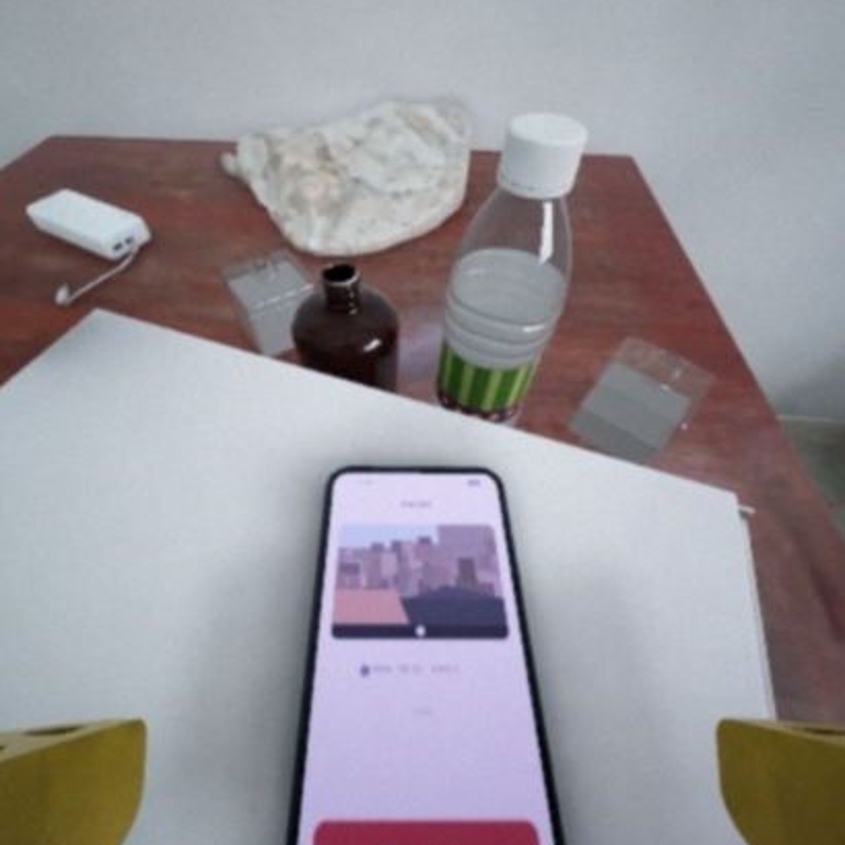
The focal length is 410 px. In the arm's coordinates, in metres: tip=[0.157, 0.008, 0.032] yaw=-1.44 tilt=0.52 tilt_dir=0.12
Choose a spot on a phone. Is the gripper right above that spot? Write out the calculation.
Phone: pixel (468, 784)
Spot straight below the gripper: (414, 742)
Error right in the image ≈ 0.016 m
Error up in the image ≈ -0.009 m
Image right, in the arm's axes = (cos(yaw), sin(yaw)) = (cos(-1.44), sin(-1.44)) = (0.130, -0.991)
Image up, in the arm's axes = (-sin(yaw), cos(yaw)) = (0.991, 0.130)
Move = error right * image right + error up * image up = 0.016 * (0.130, -0.991) + (-0.009) * (0.991, 0.130) = (-0.007, -0.017) m
Goal = tip + move = (0.157, 0.008) + (-0.007, -0.017) = (0.150, -0.009) m
Length of the move = sqrt((-0.007)^2 + (-0.017)^2) = 0.018 m
Lined up (within 0.02 m)? 0.018 < 0.02, so yes
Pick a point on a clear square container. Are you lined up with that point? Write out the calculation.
Clear square container: pixel (635, 425)
Spot straight below the gripper: (414, 742)
Error right in the image ≈ 0.172 m
Error up in the image ≈ 0.179 m
Image right, in the arm's axes = (cos(yaw), sin(yaw)) = (cos(-1.44), sin(-1.44)) = (0.130, -0.991)
Image up, in the arm's axes = (-sin(yaw), cos(yaw)) = (0.991, 0.130)
Move = error right * image right + error up * image up = 0.172 * (0.130, -0.991) + 0.179 * (0.991, 0.130) = (0.200, -0.147) m
Goal = tip + move = (0.157, 0.008) + (0.200, -0.147) = (0.357, -0.139) m
Length of the move = sqrt(0.200^2 + (-0.147)^2) = 0.248 m
Lined up (within 0.02 m)? 0.248 >= 0.02, so no
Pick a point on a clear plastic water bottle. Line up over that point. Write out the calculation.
Clear plastic water bottle: pixel (489, 330)
Spot straight below the gripper: (414, 742)
Error right in the image ≈ 0.045 m
Error up in the image ≈ 0.171 m
Image right, in the arm's axes = (cos(yaw), sin(yaw)) = (cos(-1.44), sin(-1.44)) = (0.130, -0.991)
Image up, in the arm's axes = (-sin(yaw), cos(yaw)) = (0.991, 0.130)
Move = error right * image right + error up * image up = 0.045 * (0.130, -0.991) + 0.171 * (0.991, 0.130) = (0.175, -0.022) m
Goal = tip + move = (0.157, 0.008) + (0.175, -0.022) = (0.332, -0.014) m
Length of the move = sqrt(0.175^2 + (-0.022)^2) = 0.176 m
Lined up already (within 0.02 m)? 0.176 >= 0.02, so no
